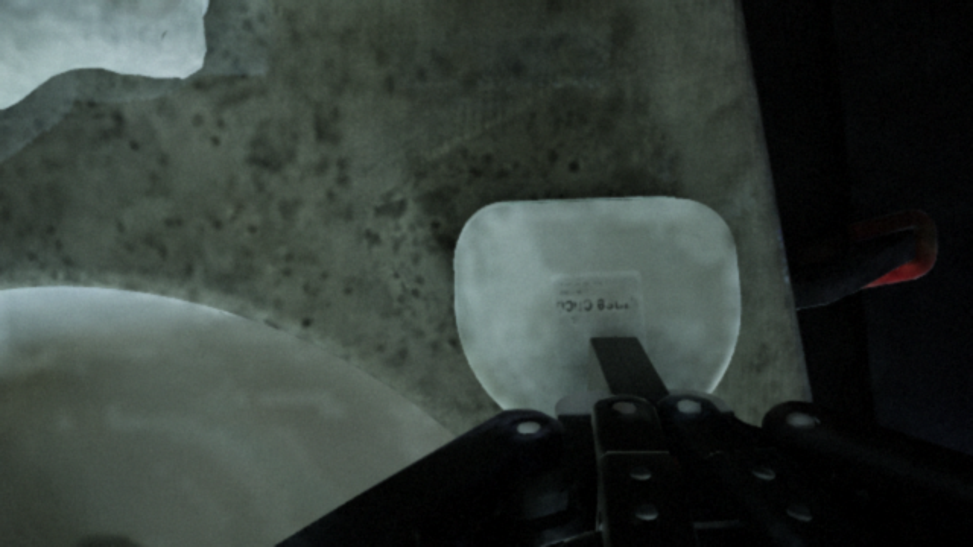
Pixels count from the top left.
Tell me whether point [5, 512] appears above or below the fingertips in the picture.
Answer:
Below
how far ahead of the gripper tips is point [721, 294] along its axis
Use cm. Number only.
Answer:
1.8
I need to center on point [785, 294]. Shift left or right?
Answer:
right
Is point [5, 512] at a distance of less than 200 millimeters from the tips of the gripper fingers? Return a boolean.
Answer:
False
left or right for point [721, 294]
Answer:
right
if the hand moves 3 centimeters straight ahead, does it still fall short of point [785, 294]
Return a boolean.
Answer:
True
